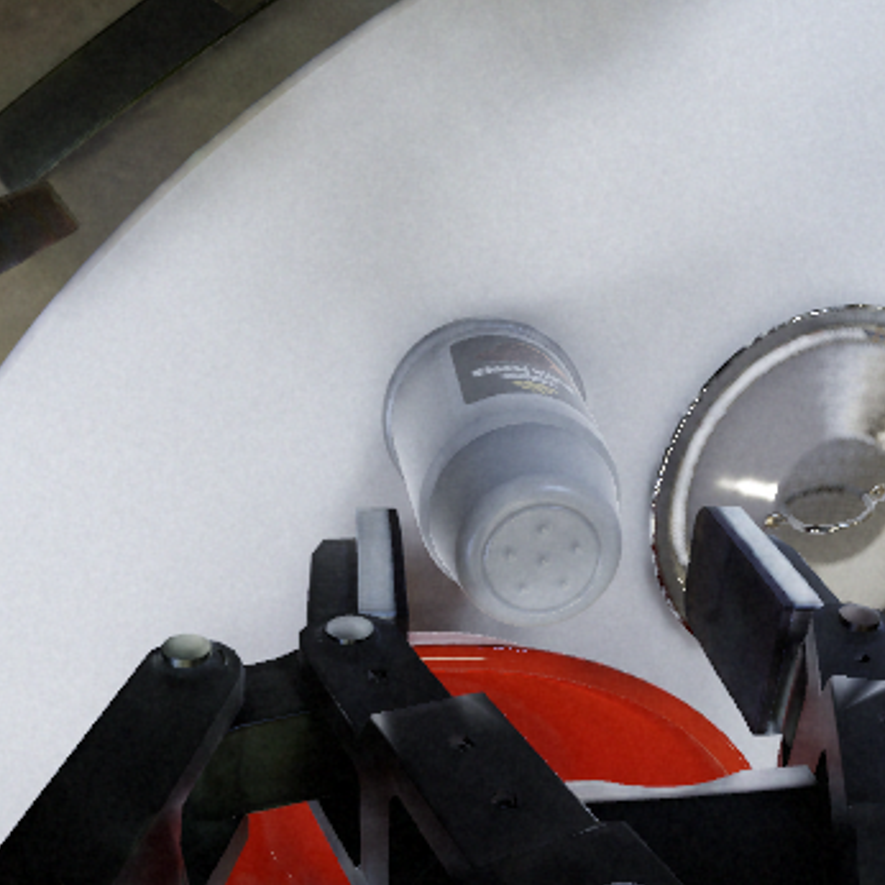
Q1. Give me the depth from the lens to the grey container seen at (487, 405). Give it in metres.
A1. The depth is 0.178 m.

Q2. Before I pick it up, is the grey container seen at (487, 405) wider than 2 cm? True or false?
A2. true

